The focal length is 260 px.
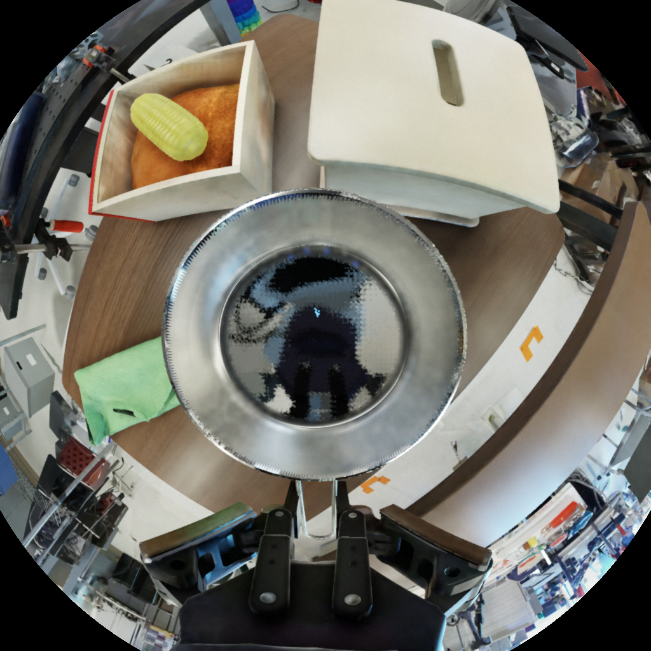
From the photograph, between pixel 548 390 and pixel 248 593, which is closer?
pixel 248 593

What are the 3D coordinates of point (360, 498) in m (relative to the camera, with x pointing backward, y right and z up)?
(-1.209, 0.193, -0.964)

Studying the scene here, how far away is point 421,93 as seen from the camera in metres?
0.087

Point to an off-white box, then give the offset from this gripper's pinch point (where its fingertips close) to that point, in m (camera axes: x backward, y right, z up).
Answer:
[414, 117], offset (0.051, 0.048, 0.209)

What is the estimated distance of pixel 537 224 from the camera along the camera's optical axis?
0.203 meters

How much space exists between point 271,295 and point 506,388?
4.382ft

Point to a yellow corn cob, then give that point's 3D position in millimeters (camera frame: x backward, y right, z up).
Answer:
[168, 135], at (-107, -96, 116)

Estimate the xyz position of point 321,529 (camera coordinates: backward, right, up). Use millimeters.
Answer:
(-1303, -27, -1316)

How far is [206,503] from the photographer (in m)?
0.303

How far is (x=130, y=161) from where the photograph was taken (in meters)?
0.142

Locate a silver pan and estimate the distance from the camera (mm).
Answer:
[333, 309], 120 mm

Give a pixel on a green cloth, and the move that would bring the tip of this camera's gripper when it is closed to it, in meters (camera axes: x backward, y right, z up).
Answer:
[119,406], offset (-0.101, -0.258, 0.005)

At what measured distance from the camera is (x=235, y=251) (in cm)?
10.3

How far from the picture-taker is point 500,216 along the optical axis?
0.204m

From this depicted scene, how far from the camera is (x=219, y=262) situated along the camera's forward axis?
0.103 metres

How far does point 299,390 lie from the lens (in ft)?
0.425

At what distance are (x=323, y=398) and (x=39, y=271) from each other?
1820mm

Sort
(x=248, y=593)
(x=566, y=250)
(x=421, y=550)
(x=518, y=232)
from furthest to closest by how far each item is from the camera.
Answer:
(x=566, y=250), (x=518, y=232), (x=421, y=550), (x=248, y=593)

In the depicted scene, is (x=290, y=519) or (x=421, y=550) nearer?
(x=421, y=550)

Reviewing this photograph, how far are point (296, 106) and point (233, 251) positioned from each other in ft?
0.627

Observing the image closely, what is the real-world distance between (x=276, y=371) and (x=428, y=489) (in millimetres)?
1547
